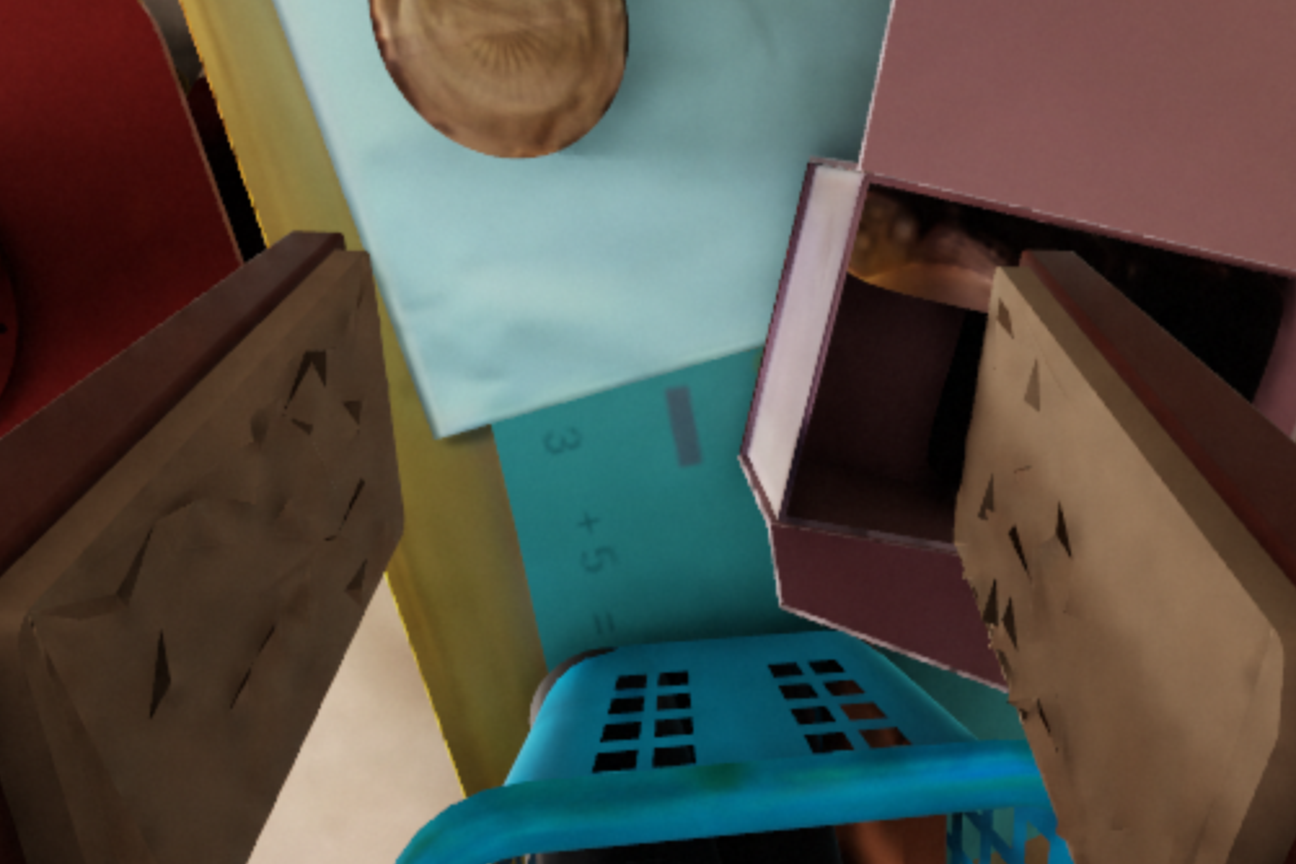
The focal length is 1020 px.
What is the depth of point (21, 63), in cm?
71.9
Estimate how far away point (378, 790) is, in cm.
117.2
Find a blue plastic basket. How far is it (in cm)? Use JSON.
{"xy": [950, 764], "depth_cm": 22.4}
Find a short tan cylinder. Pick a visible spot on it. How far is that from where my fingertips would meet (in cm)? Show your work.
Where the fingertips would meet: at (682, 402), depth ≈ 7.3 cm
Short tan cylinder: at (531, 29), depth ≈ 24.4 cm
Ahead = object depth - fingertip depth = 24.4 - 7.3 = 17.1 cm
Right of the fingertips ≈ -4.2 cm
Down from the fingertips ≈ -8.8 cm
Distance = √(ahead² + right² + down²) = √(17.1² + (-4.2)² + (-8.8)²) = 19.7 cm
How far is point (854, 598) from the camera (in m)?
0.26
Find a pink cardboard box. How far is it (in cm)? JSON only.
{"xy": [1198, 125], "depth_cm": 26.3}
